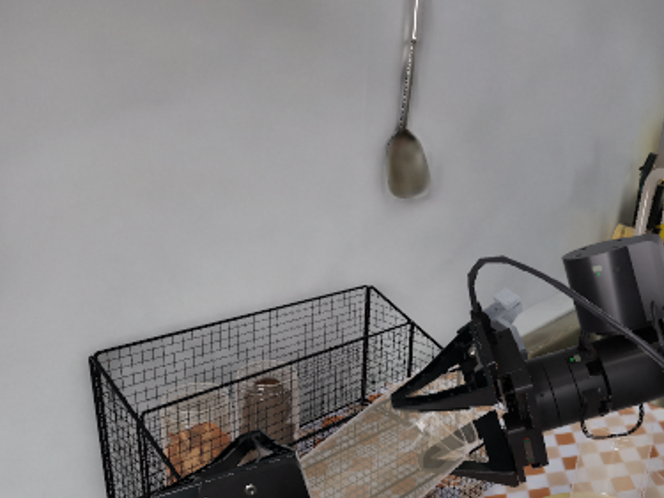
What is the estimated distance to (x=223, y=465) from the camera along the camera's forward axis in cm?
32.9

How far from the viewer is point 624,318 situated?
0.430m

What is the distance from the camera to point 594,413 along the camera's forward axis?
1.457 feet

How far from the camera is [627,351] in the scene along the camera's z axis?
0.439 metres

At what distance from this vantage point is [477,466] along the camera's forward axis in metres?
0.482

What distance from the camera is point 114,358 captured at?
0.717 meters
